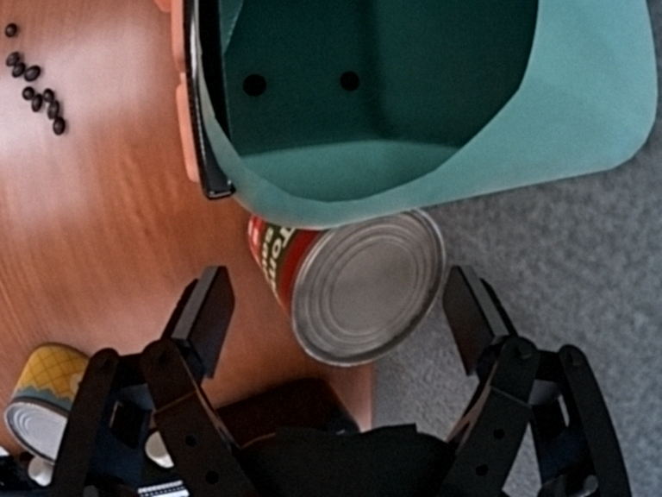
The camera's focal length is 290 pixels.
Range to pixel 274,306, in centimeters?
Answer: 18.4 cm
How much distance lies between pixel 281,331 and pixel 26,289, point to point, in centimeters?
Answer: 17.6 cm
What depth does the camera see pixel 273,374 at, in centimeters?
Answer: 20.4 cm
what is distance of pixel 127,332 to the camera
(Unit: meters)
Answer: 0.145 m
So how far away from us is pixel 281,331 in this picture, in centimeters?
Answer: 19.3 cm
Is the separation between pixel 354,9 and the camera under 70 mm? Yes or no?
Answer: no
